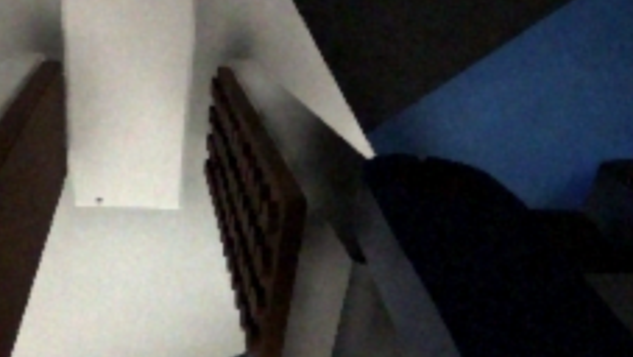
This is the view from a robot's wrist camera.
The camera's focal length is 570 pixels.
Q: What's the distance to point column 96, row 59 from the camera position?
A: 0.092 m
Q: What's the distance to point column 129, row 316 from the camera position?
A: 0.127 m
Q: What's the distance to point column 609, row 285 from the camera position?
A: 0.045 m
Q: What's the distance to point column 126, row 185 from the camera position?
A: 0.104 m
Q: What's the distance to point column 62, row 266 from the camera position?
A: 0.115 m
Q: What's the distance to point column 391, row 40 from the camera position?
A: 0.508 m
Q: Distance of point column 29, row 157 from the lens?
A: 0.062 m
